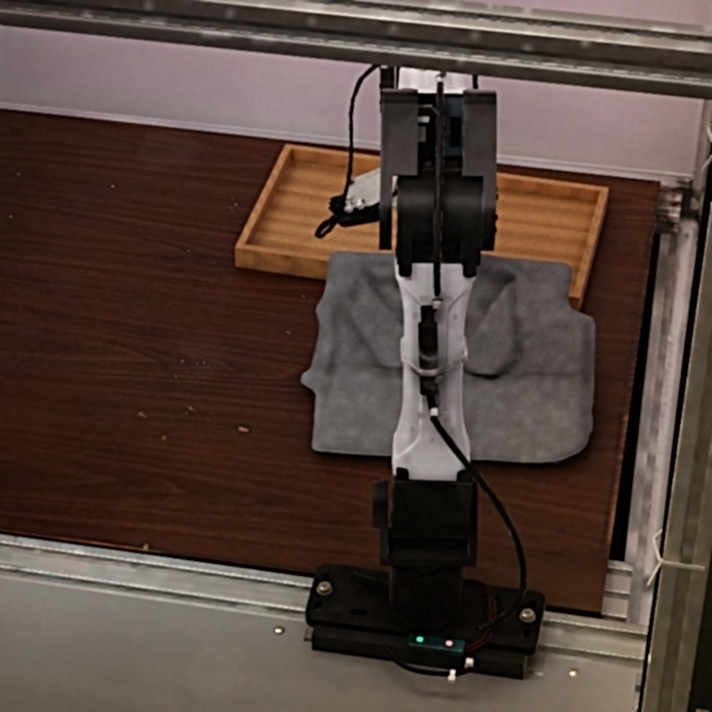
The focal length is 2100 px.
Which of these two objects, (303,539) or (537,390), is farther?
(537,390)

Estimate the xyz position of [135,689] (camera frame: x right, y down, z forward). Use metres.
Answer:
(-0.185, 0.281, 1.771)

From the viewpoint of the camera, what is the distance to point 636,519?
200.2 cm

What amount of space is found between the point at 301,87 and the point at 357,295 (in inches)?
17.18

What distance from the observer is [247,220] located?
2321 mm

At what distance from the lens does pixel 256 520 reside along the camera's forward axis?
6.363ft

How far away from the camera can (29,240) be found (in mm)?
2287

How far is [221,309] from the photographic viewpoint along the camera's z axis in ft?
7.195

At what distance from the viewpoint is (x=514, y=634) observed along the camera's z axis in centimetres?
178.9

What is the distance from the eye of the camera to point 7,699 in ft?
5.778

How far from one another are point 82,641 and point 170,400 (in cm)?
33.5

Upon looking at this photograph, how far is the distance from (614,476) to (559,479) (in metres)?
0.052

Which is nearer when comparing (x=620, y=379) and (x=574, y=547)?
(x=574, y=547)

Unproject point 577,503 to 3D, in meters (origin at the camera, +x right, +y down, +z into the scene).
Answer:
(0.206, 0.138, 1.959)

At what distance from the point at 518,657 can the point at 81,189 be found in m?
0.861

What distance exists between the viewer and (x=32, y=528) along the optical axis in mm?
1929
